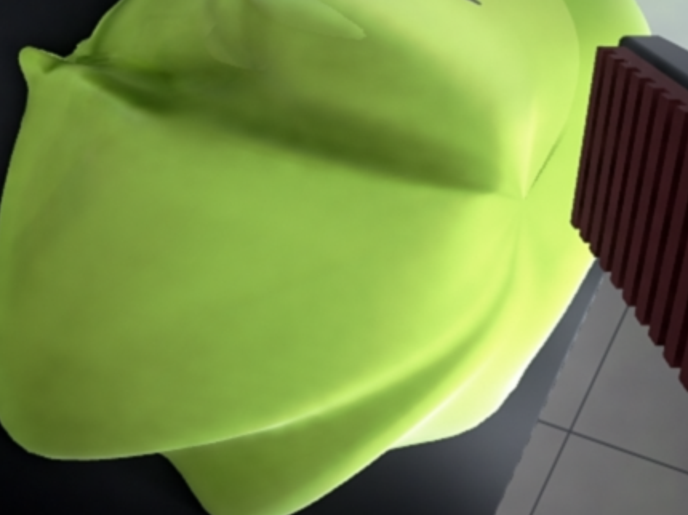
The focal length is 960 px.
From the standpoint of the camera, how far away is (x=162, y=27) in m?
0.405

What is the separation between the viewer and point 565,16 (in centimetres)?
27.2

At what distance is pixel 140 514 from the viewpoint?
1.671 ft

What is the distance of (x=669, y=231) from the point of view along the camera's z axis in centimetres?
9.0

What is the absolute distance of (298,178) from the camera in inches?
12.05

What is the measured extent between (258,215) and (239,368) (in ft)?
0.207

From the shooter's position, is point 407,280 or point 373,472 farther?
point 373,472

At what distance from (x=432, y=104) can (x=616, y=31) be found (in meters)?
0.055

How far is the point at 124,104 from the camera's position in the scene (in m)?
0.382

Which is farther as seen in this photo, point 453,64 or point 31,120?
point 31,120

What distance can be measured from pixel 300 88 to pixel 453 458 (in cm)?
29.1

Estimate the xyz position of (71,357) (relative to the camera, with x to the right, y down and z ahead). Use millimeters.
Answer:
(-118, 43, 407)

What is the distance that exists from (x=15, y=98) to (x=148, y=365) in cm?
16.5

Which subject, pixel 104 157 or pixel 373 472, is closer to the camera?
pixel 104 157

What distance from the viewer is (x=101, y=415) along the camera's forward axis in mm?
408

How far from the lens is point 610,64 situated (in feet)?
0.351

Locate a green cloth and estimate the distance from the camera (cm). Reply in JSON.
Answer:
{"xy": [264, 303], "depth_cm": 32.9}

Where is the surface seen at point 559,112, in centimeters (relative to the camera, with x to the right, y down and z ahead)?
(5.8, -3.9, 26.7)
